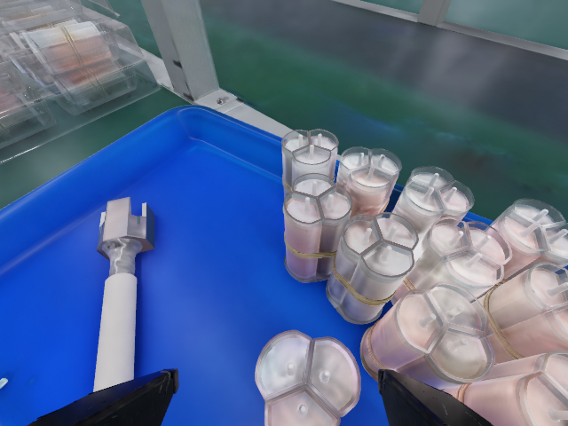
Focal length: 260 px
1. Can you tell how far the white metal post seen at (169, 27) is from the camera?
256 millimeters
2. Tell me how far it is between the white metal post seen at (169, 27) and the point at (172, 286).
240 millimeters
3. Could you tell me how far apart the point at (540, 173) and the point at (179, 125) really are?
342 millimeters
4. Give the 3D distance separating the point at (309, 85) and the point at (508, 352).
329 millimeters
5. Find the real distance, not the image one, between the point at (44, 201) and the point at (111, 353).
126 millimeters
